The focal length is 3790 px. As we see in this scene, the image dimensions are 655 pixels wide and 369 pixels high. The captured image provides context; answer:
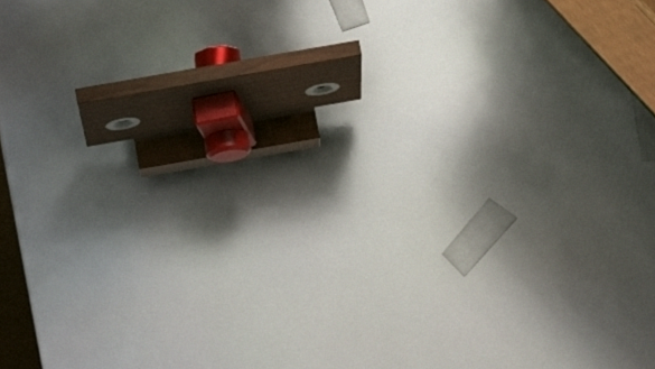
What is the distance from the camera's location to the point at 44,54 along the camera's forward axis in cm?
147.2

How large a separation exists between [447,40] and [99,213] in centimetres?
15.1

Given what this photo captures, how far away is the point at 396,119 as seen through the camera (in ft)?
4.804

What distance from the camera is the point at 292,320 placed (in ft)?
4.731

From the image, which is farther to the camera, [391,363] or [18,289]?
[18,289]

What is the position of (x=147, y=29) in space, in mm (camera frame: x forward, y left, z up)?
(1475, 70, 60)

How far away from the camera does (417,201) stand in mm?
1455

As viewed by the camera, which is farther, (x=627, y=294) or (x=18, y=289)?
(x=18, y=289)

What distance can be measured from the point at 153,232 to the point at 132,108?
0.065 m

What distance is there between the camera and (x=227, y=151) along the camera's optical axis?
1.415m

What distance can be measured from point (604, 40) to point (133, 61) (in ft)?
0.702

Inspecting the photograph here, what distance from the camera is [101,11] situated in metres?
1.477

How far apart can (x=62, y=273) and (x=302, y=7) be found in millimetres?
141

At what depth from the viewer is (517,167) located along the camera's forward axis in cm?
145.9

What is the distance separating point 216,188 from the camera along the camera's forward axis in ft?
4.780

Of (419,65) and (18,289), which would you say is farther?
(18,289)

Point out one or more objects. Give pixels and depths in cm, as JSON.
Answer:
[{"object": "rack", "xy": [170, 131], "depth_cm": 144.3}, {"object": "red block", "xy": [232, 126], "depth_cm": 141.2}]

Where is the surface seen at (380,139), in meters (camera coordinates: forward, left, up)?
(1.462, -0.020, 0.017)
